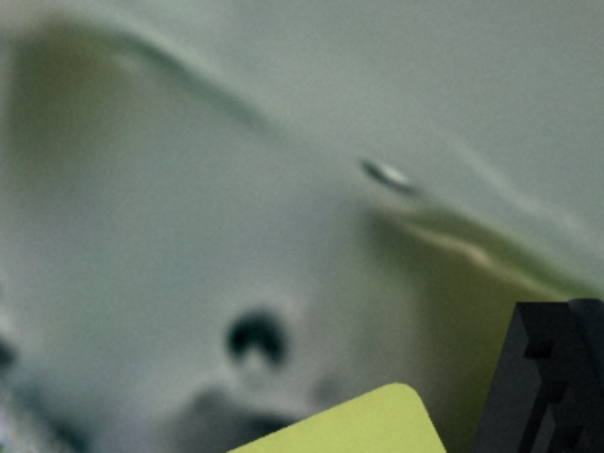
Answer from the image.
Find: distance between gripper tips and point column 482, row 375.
around 0.17 metres
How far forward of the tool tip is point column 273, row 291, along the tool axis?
around 0.12 metres
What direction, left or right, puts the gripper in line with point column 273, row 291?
right
